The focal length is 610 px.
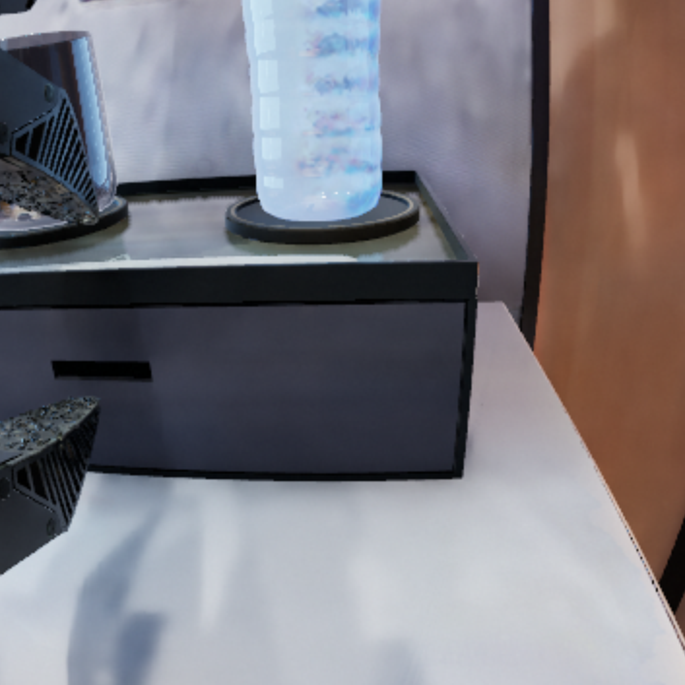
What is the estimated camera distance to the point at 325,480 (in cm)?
22.6

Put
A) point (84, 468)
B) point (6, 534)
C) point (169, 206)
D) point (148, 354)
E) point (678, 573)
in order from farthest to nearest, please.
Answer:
1. point (678, 573)
2. point (169, 206)
3. point (148, 354)
4. point (84, 468)
5. point (6, 534)

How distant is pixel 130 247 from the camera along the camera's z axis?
9.54 inches

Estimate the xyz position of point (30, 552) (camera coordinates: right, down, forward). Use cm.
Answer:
(-7.4, 5.2, 12.7)

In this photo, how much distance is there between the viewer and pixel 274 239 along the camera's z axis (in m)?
0.24

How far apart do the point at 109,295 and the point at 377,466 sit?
0.11 metres

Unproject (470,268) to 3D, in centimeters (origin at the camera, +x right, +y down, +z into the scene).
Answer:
(4.1, -2.3, 18.9)

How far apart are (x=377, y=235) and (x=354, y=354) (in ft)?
0.20

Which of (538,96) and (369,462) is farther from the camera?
(538,96)

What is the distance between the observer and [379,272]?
0.19m

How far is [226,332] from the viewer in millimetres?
200

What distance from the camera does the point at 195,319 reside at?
0.20 m

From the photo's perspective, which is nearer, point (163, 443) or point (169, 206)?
point (163, 443)

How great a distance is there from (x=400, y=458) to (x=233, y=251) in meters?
0.10

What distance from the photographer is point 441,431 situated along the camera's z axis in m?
0.21

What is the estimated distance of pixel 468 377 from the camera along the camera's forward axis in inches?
8.10
